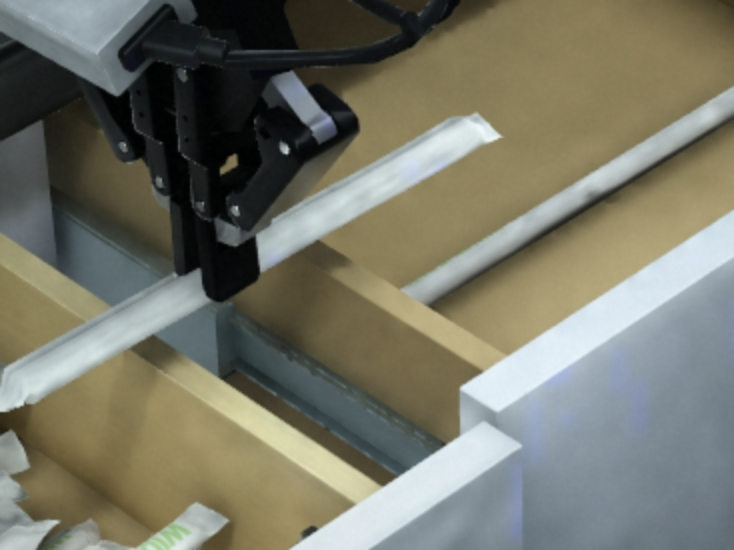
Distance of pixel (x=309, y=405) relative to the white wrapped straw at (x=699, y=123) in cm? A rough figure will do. 25
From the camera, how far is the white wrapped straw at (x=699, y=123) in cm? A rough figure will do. 144
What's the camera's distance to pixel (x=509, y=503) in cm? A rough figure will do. 114
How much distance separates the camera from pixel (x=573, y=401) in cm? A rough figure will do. 118
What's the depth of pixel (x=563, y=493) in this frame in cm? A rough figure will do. 120
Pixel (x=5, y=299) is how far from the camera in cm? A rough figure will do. 127
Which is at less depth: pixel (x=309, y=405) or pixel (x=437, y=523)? pixel (x=437, y=523)
